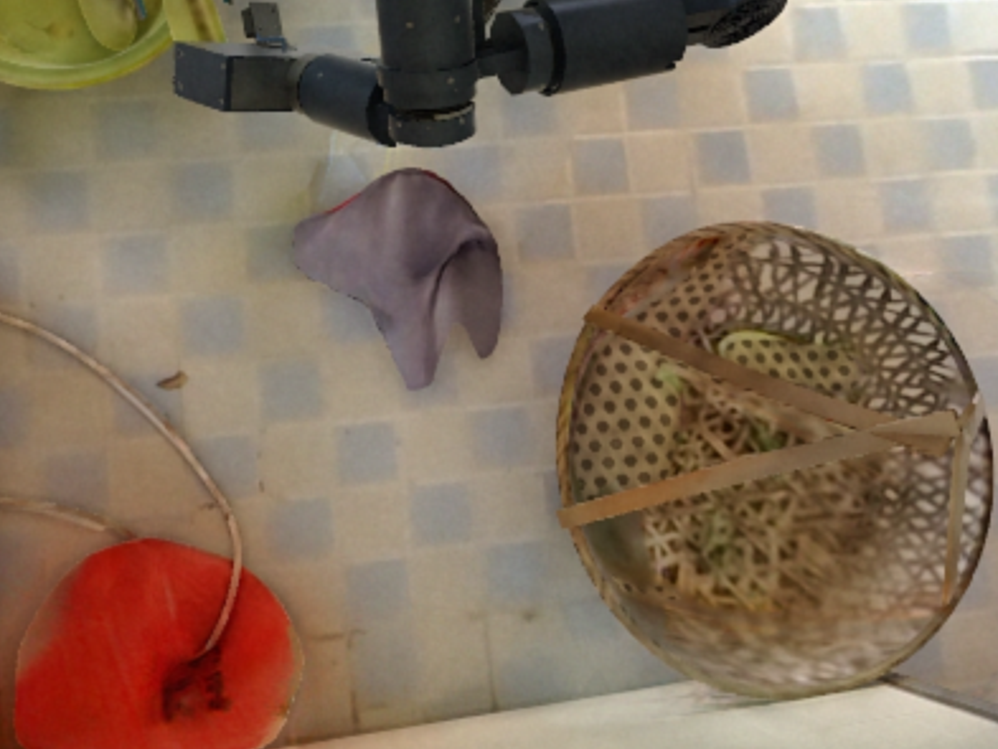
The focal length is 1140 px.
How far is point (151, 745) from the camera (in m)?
1.08
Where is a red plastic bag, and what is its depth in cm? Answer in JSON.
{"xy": [143, 641], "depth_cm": 109.2}
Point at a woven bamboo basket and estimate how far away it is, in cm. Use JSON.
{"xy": [768, 496], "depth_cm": 127.0}
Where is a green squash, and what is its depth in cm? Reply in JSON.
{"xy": [184, 19], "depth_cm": 99.7}
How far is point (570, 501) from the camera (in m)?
1.09
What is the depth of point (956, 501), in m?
0.94
